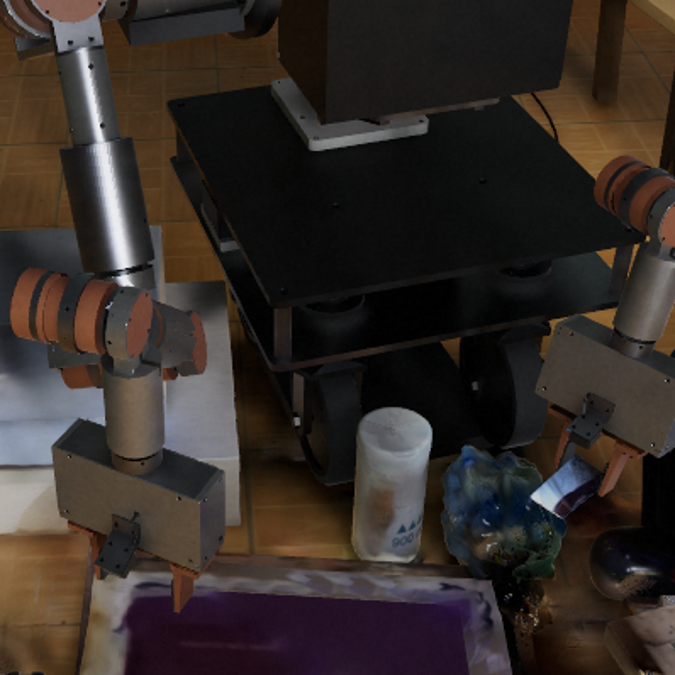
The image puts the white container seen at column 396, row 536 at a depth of 1.59 meters.
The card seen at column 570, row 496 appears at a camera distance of 1.33 meters.
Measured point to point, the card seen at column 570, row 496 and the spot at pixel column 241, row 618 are 0.42 meters apart.
